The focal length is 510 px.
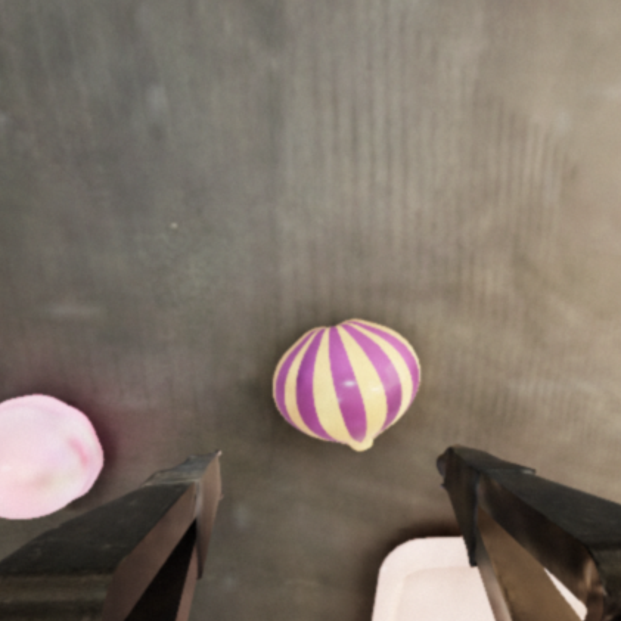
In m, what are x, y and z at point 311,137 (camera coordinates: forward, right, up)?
(0.187, 0.001, 0.057)

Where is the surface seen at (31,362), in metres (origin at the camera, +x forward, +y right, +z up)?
(0.195, -0.104, -0.021)

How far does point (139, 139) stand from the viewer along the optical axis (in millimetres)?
187

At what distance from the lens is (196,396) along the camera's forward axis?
7.70 inches

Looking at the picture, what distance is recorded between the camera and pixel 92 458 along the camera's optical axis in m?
0.181

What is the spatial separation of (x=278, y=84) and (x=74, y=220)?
0.277ft

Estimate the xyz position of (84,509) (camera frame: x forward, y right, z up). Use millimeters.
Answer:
(200, -91, -82)

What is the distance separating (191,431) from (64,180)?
9.9 cm

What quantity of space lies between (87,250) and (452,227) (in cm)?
13.1

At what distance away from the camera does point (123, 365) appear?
19.5 centimetres

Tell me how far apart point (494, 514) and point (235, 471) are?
117mm

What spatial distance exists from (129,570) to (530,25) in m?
0.200

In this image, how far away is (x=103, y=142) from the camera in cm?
18.7

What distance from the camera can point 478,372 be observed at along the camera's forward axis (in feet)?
0.637

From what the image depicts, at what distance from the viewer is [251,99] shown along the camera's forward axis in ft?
0.610

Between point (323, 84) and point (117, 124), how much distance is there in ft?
0.232

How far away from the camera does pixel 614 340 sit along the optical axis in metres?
0.193

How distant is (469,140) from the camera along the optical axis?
187mm
